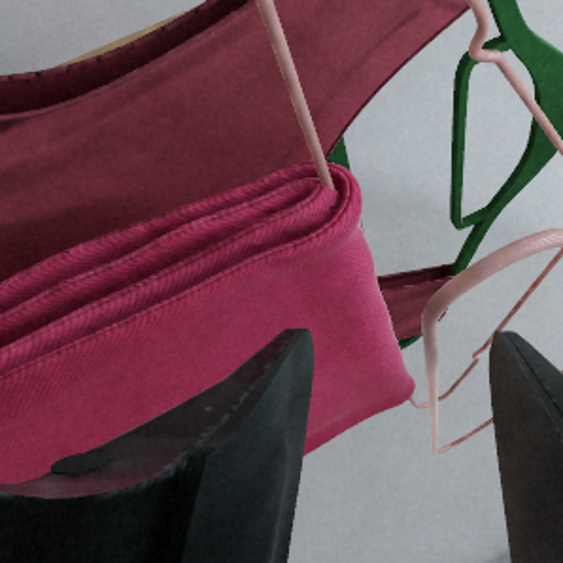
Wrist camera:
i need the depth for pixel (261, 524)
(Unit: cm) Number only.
9.4

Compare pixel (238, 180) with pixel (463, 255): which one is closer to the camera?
pixel (238, 180)

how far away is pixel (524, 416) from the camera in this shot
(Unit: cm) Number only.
10.7

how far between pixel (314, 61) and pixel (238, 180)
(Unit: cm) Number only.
5.9

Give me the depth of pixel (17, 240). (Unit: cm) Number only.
25.2

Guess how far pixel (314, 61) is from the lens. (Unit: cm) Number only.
24.4

